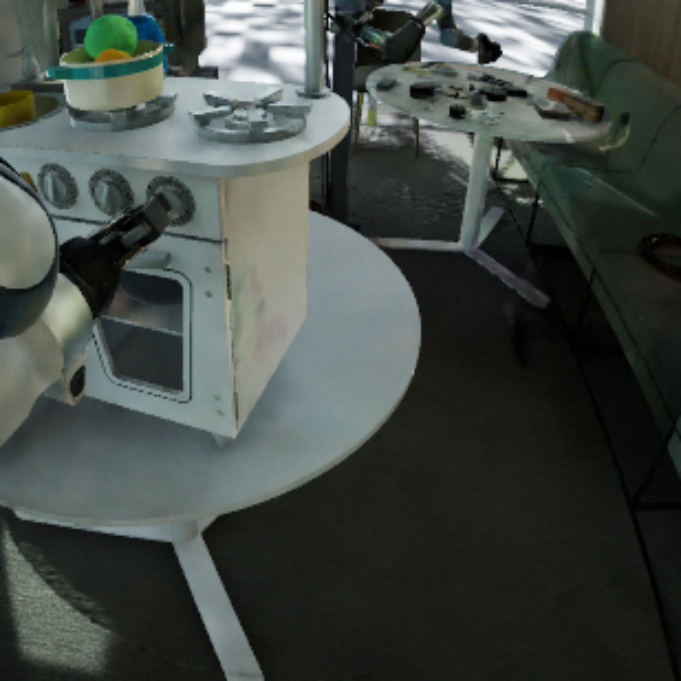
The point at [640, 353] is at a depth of 184 centimeters.
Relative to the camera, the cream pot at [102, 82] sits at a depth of 64 centimeters.
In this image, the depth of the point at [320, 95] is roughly 79 centimeters.
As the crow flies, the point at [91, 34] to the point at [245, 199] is 27 centimeters.
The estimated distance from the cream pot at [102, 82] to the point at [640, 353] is 169 centimeters.
